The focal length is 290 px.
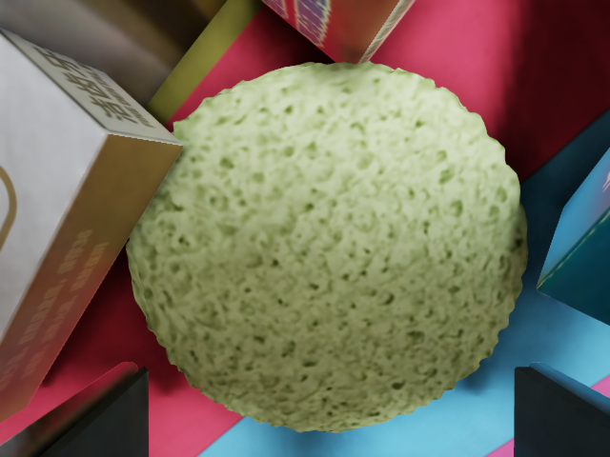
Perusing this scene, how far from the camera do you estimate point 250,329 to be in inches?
2.43

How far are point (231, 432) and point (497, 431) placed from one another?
0.080 m

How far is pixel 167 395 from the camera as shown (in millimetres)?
82

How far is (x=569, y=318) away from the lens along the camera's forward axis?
76 mm

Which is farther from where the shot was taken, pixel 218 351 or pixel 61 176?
pixel 218 351

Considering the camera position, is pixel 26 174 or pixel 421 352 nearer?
pixel 26 174

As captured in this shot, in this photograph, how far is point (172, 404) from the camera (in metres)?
0.083

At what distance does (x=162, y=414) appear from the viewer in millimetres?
84

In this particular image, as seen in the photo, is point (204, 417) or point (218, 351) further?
point (204, 417)

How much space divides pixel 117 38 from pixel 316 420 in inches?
3.38

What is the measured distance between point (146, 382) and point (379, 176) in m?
0.063

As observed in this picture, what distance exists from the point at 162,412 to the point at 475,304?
0.088 meters

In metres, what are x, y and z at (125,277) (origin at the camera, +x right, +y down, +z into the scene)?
(-0.045, 0.012, 0.073)

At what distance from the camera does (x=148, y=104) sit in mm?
62

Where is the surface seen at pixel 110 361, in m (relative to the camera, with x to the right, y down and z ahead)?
(-0.052, 0.035, 0.078)

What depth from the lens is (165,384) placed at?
81 mm

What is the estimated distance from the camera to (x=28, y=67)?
3.7 cm
